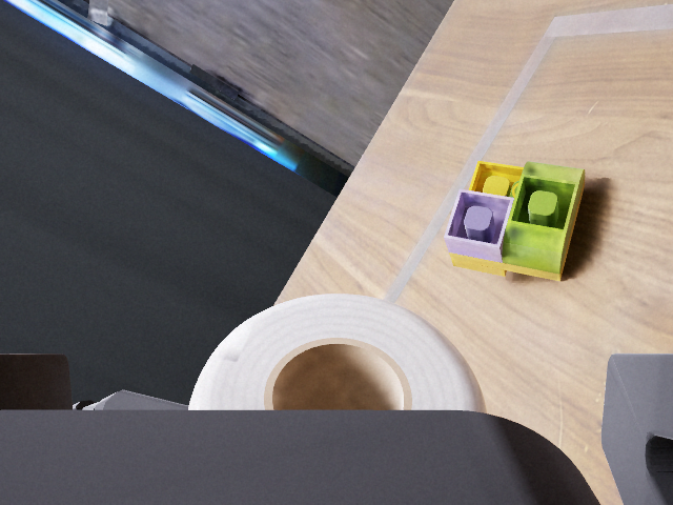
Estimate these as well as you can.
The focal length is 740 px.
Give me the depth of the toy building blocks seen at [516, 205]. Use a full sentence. The camera is separated from the toy building blocks seen at [516, 205] by 41.3cm.
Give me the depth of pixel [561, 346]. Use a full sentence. The camera is separated from pixel [561, 346] by 38.9cm.
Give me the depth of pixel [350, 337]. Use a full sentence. The camera is separated from pixel [350, 337] by 13.2cm.
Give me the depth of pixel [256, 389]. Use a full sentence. The camera is separated from pixel [256, 389] by 12.3cm.
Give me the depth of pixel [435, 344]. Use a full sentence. The camera is separated from pixel [435, 344] by 13.1cm.
